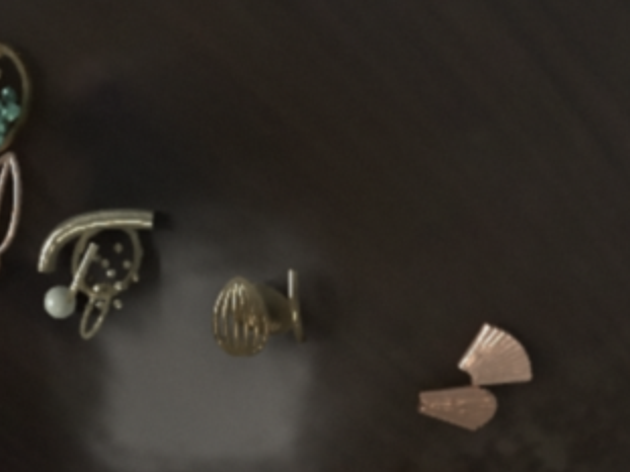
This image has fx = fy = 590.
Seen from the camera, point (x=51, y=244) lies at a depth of 12.6 centimetres.
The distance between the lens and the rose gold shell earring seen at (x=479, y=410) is 15.1 centimetres.
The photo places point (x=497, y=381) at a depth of 15.0 centimetres.
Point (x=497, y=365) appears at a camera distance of 14.8 centimetres.
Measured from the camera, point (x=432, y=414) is 15.2 centimetres away.
